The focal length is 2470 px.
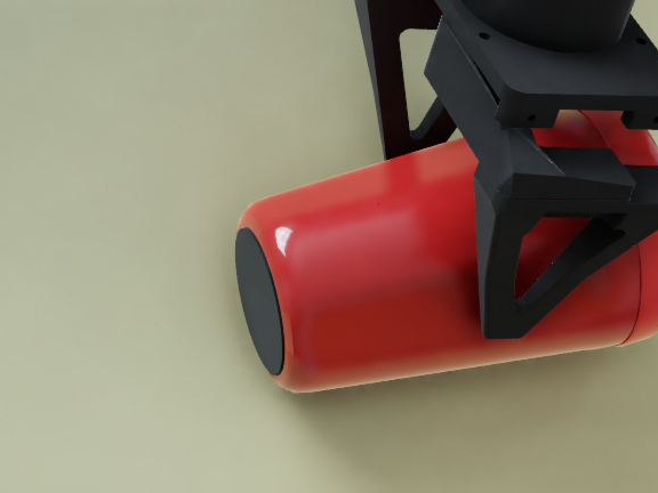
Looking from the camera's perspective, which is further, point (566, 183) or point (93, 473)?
point (93, 473)

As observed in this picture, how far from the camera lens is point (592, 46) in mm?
777

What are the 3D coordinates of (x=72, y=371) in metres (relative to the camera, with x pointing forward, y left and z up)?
(0.843, 0.087, -0.043)

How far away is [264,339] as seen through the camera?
0.838 metres

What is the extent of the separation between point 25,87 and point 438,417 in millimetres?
187

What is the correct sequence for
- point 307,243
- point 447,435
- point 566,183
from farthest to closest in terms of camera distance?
point 447,435, point 307,243, point 566,183

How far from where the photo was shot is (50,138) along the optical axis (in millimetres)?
868

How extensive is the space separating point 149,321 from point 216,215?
4.8 cm

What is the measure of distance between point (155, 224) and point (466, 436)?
0.133 m

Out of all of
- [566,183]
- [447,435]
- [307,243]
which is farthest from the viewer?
[447,435]

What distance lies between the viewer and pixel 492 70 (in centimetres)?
75.7

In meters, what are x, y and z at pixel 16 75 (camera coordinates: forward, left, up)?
(0.872, 0.110, 0.060)

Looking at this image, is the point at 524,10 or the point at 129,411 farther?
the point at 129,411

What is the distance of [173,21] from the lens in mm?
896

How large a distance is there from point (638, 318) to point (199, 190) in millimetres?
162

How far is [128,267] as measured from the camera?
0.861 metres

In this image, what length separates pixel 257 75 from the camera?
899mm

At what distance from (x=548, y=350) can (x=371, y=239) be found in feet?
0.264

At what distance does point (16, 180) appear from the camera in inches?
33.81

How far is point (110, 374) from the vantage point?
2.776ft

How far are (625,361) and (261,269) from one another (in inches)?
6.30

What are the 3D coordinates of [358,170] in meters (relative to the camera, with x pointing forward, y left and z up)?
(0.842, -0.010, 0.026)

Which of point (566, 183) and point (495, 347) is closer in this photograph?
point (566, 183)
